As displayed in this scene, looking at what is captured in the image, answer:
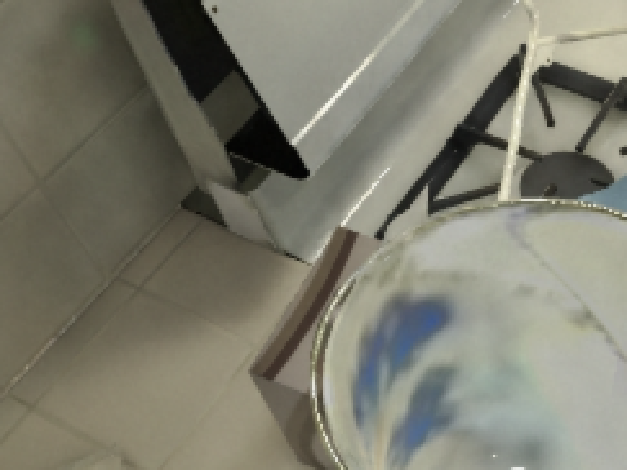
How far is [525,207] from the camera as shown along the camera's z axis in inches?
7.36

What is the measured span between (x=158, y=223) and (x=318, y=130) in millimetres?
195

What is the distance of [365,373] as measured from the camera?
17.9cm

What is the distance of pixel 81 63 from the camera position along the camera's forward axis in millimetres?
597

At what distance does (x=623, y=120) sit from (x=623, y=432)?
0.581 m

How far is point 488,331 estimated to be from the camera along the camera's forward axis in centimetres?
20.8

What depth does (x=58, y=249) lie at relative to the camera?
2.098 ft

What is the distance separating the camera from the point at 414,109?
75.8 cm

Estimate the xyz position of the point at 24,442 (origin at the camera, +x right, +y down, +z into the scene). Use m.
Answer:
(-0.193, 0.146, 0.618)

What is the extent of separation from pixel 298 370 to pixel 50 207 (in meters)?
0.245

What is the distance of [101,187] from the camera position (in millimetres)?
651

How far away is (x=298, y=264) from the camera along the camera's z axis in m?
0.668

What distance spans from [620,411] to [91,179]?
1.634 ft

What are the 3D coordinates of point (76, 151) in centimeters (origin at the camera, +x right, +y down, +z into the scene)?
(-15.3, -5.3, 62.1)
